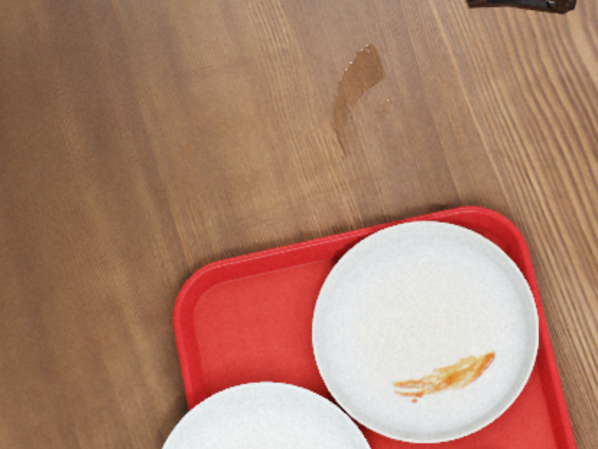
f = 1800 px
Question: How far into the scene is point x=187, y=225, counting from the camera?
[A] 1.5 metres
[B] 0.8 metres
Answer: A

Question: So how far away from us is point x=587, y=419 in this picture?
[A] 2.9 metres
[B] 11.8 metres
[C] 5.9 metres
[D] 1.5 metres
Answer: D

Question: Guess how far point x=529, y=74 is from the lens.
[A] 1.5 metres
[B] 0.4 metres
[C] 1.0 metres
[D] 0.6 metres
Answer: A

Question: Camera distance of point x=484, y=57?
[A] 5.7 metres
[B] 3.0 metres
[C] 0.8 metres
[D] 1.5 metres
Answer: D

Question: Report the depth value at point x=111, y=352.
[A] 3.2 metres
[B] 1.5 metres
Answer: B

Question: Camera distance of point x=77, y=341?
[A] 3.0 metres
[B] 1.5 metres
[C] 2.1 metres
[D] 1.1 metres
Answer: B

Question: If I drew a straight line from point x=587, y=419 to point x=77, y=341, how long would it be?
[A] 0.4 metres
[B] 0.7 metres
Answer: A

Question: What is the depth value of point x=243, y=231?
[A] 1.0 metres
[B] 1.5 metres
Answer: B

